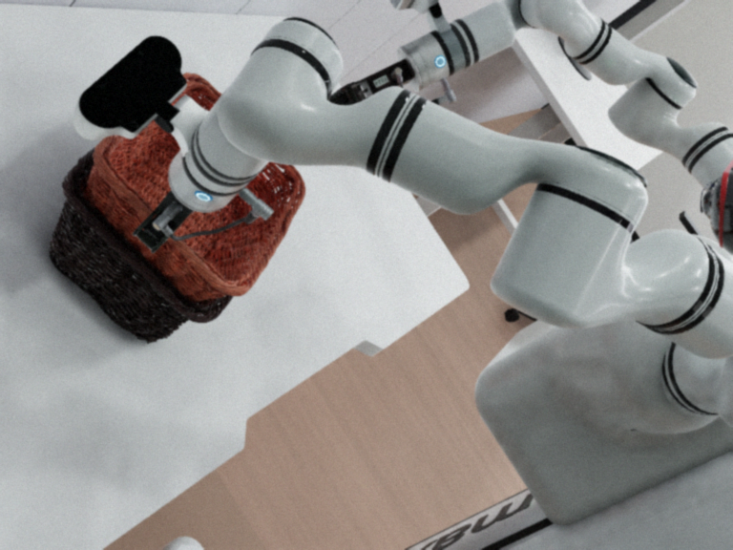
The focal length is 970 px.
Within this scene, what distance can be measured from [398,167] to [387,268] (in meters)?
0.94

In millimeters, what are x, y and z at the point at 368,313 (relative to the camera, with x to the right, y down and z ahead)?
(4, 57, 1424)

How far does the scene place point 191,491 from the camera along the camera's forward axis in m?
2.01

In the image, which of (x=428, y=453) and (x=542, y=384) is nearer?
(x=542, y=384)

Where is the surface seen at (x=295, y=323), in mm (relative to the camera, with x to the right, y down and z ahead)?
(-93, 63, 1264)

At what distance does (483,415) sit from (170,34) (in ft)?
2.45

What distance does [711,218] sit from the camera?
2.998 feet

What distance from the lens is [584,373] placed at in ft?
3.04

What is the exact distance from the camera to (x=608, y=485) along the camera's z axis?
98.4 centimetres

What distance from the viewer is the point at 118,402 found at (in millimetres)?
955

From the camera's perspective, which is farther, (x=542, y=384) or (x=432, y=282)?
(x=432, y=282)

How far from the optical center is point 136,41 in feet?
4.35

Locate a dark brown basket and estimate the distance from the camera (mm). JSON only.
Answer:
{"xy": [73, 241], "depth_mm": 949}

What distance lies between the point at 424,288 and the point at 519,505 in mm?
537

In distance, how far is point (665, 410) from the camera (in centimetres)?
86.5

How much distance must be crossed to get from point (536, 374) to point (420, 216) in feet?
2.60

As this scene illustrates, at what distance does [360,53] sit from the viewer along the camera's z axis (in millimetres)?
2314

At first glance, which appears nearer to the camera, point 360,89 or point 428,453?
point 360,89
